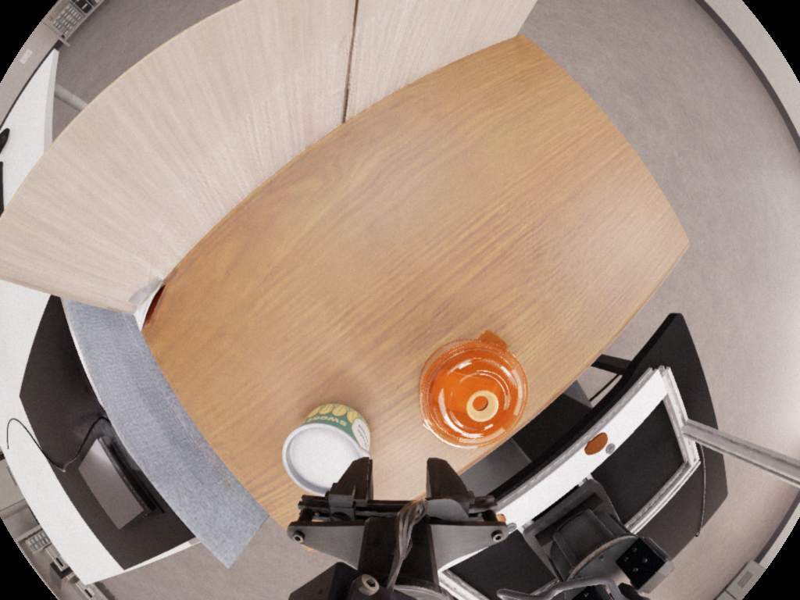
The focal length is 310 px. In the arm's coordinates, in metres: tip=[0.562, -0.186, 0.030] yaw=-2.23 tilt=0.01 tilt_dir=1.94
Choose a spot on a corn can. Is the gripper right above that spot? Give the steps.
Corn can: pixel (351, 419)
Where the gripper would land: (400, 422)
Error right in the picture ~ -0.041 m
Error up in the picture ~ 0.012 m
Picture right, in the arm's axes = (cos(yaw), sin(yaw)) = (cos(-2.23), sin(-2.23)) = (-0.612, -0.790)
Picture up, in the arm's axes = (-sin(yaw), cos(yaw)) = (0.790, -0.612)
Move = error right * picture right + error up * picture up = -0.041 * (-0.612, -0.790) + 0.012 * (0.790, -0.612) = (0.035, 0.025) m
New position = tip + move = (0.562, -0.186) + (0.035, 0.025) = (0.597, -0.161) m
Length of the move = sqrt(0.035**2 + 0.025**2) = 0.043 m
Lined up (within 0.02 m)? 0.043 >= 0.02, so no
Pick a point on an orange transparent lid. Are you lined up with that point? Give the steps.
Orange transparent lid: pixel (480, 397)
Where the gripper would land: (400, 422)
Error right in the picture ~ 0.059 m
Error up in the picture ~ 0.040 m
Picture right, in the arm's axes = (cos(yaw), sin(yaw)) = (cos(-2.23), sin(-2.23)) = (-0.612, -0.790)
Picture up, in the arm's axes = (-sin(yaw), cos(yaw)) = (0.790, -0.612)
Move = error right * picture right + error up * picture up = 0.059 * (-0.612, -0.790) + 0.040 * (0.790, -0.612) = (-0.005, -0.071) m
New position = tip + move = (0.562, -0.186) + (-0.005, -0.071) = (0.557, -0.257) m
Length of the move = sqrt((-0.005)**2 + (-0.071)**2) = 0.071 m
Lined up (within 0.02 m)? 0.071 >= 0.02, so no
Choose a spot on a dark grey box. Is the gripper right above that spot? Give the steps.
Dark grey box: pixel (119, 483)
Where the gripper would land: (400, 422)
Error right in the picture ~ -0.363 m
Error up in the picture ~ -0.127 m
Picture right, in the arm's axes = (cos(yaw), sin(yaw)) = (cos(-2.23), sin(-2.23)) = (-0.612, -0.790)
Picture up, in the arm's axes = (-sin(yaw), cos(yaw)) = (0.790, -0.612)
Move = error right * picture right + error up * picture up = -0.363 * (-0.612, -0.790) + (-0.127) * (0.790, -0.612) = (0.122, 0.364) m
New position = tip + move = (0.562, -0.186) + (0.122, 0.364) = (0.684, 0.178) m
Length of the move = sqrt(0.122**2 + 0.364**2) = 0.384 m
Lined up (within 0.02 m)? 0.384 >= 0.02, so no
